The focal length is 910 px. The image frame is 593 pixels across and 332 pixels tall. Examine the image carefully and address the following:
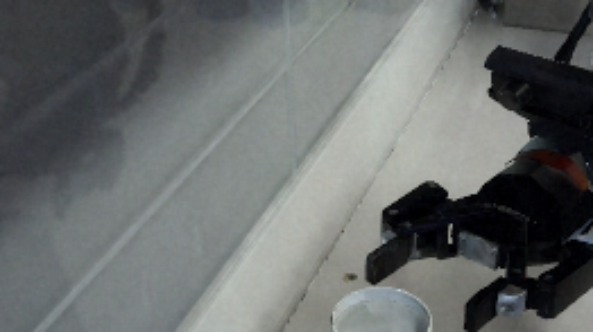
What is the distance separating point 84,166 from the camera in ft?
1.546

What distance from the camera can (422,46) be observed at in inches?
42.67

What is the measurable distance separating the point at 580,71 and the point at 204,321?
12.03 inches

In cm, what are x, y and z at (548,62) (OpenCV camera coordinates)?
(17.3, -7.1, 61.8)

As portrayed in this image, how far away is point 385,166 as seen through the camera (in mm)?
972

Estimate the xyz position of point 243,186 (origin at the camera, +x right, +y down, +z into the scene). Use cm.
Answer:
(-3.9, 1.5, 66.9)

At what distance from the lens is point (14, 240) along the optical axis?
0.426 m

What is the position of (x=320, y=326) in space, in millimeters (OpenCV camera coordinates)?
(20, 135, 756)

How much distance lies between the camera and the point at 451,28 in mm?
1224

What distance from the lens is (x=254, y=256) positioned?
0.688 m

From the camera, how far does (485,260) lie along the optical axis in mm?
593

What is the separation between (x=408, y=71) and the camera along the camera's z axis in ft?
3.418

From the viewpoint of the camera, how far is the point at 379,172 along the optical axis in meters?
0.961
